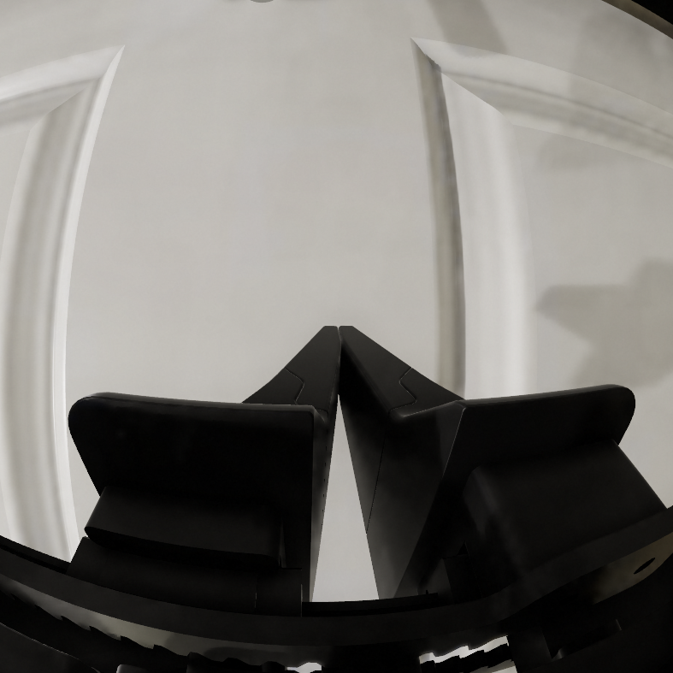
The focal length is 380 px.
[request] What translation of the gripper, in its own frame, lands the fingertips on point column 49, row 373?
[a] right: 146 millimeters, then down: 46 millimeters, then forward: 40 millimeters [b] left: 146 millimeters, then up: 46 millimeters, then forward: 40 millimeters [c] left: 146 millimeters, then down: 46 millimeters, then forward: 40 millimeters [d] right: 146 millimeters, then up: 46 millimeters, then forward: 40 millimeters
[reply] [c] left: 146 millimeters, then down: 46 millimeters, then forward: 40 millimeters
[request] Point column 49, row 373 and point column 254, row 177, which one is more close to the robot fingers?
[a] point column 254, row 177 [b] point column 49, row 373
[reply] [a] point column 254, row 177
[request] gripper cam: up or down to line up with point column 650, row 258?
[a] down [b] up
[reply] [b] up
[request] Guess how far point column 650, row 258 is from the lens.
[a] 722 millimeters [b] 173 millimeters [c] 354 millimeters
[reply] [b] 173 millimeters
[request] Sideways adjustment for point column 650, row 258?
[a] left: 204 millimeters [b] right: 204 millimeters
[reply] [b] right: 204 millimeters
